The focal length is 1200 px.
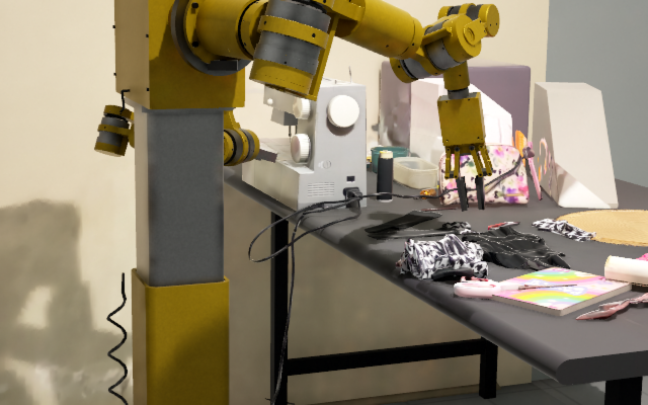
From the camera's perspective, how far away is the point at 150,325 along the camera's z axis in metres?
2.211

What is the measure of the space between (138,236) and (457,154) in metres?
0.648

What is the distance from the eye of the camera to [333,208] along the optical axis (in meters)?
2.651

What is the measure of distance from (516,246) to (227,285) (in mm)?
571

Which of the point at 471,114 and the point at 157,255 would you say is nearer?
the point at 157,255

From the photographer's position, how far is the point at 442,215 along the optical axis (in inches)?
105.31

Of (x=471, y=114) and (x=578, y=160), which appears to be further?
(x=578, y=160)

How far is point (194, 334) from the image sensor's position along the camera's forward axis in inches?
88.18

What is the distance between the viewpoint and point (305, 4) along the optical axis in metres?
1.790

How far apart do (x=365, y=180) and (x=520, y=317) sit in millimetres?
909

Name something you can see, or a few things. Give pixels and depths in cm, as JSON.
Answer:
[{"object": "crumpled houndstooth garment", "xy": [459, 257], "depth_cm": 208.5}, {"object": "white angular block", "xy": [562, 109], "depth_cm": 294.3}, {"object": "black power cord", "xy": [352, 192], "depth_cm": 270.0}, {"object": "rainbow notebook", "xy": [578, 297], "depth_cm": 196.7}, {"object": "cream paper roll", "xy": [621, 269], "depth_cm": 205.3}, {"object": "flat dark cloth", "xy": [416, 216], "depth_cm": 264.8}]

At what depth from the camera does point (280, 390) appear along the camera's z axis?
3525 mm

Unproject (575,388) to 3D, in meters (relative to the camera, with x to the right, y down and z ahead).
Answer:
(0.815, 0.602, 3.895)

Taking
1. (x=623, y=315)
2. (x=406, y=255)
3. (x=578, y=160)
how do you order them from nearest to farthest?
(x=623, y=315)
(x=406, y=255)
(x=578, y=160)

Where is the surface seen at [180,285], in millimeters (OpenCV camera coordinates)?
(-265, 152, 2222)

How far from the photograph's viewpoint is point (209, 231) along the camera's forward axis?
7.288 feet

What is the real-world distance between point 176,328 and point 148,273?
0.114 meters

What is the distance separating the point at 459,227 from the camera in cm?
252.0
